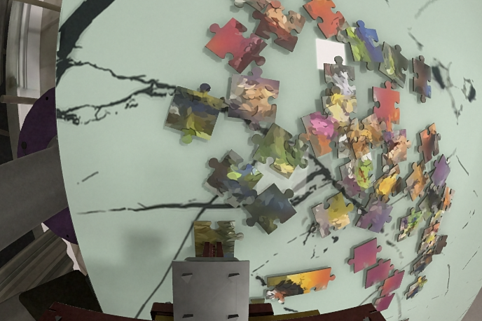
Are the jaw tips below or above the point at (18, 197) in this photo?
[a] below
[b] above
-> a
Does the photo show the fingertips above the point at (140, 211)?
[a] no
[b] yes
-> a
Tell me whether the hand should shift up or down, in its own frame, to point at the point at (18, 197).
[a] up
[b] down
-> b
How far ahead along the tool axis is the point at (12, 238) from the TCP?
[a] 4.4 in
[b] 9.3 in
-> a
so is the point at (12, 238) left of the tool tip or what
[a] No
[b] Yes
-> b
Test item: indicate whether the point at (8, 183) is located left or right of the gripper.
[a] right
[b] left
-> b
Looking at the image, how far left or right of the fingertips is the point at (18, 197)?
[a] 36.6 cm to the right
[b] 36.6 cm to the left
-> b
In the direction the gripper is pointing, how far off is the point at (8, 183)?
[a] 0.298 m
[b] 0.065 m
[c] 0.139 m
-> c
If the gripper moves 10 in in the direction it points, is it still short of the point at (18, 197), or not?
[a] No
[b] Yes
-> a
